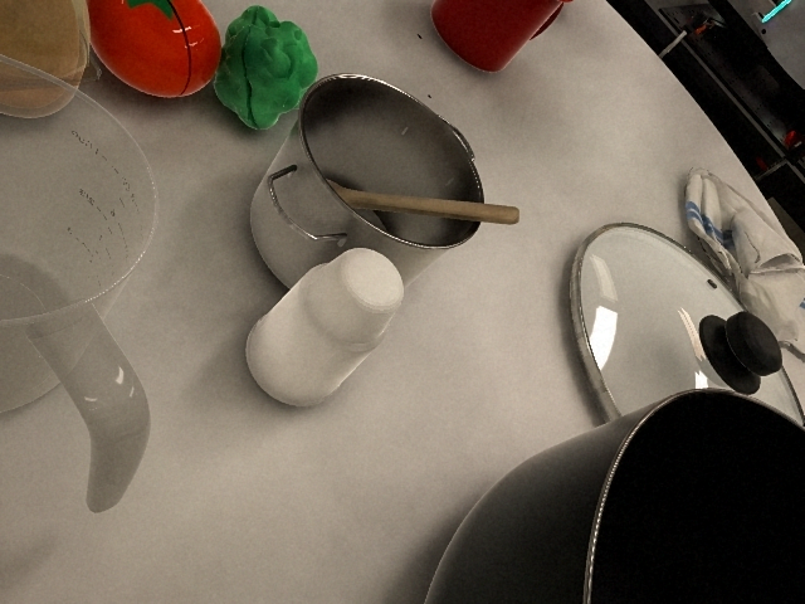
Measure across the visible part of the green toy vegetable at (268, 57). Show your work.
Actual size ≈ 5.3 cm
Edge pixels: (236, 111), (291, 21)
Size in pixels = √((291 − 236)² + (111 − 21)²) = 105 px
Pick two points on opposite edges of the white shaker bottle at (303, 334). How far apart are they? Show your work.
Actual size ≈ 4.1 cm
Edge pixels: (274, 306), (347, 376)
Size in pixels = √((347 − 274)² + (376 − 306)²) = 101 px
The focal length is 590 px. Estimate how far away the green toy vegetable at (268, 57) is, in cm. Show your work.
Distance = focal length × actual size / size in pixels = 590 × 5.3 / 105 = 29.8 cm
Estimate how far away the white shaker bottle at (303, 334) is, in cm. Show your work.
Distance = focal length × actual size / size in pixels = 590 × 4.1 / 101 = 24.0 cm
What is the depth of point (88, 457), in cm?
20.3
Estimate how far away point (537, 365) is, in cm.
35.2
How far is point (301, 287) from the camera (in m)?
0.223
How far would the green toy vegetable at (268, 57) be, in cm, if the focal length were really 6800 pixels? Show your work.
Distance = focal length × actual size / size in pixels = 6800 × 5.3 / 105 = 343.2 cm
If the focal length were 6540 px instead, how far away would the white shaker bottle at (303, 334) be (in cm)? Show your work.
Distance = focal length × actual size / size in pixels = 6540 × 4.1 / 101 = 265.5 cm
